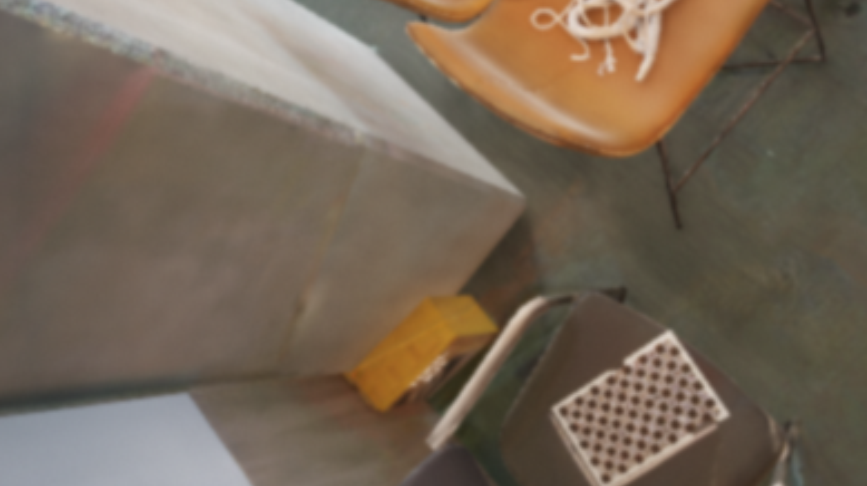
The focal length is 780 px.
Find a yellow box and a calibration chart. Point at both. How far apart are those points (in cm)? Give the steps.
Yellow box: at (431, 362), depth ~ 197.4 cm
Calibration chart: at (631, 404), depth ~ 157.8 cm
Difference in the image plane ~ 41.3 cm
Depth difference = 197.4 - 157.8 = 39.6 cm
Distance = sqrt(difference in the image plane**2 + depth difference**2) = sqrt(41.3**2 + 39.6**2) = 57.2 cm
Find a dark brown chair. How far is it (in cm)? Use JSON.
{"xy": [721, 462], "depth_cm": 149.5}
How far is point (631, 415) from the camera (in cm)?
157.6
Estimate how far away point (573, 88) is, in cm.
140.4
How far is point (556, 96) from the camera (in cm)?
137.6
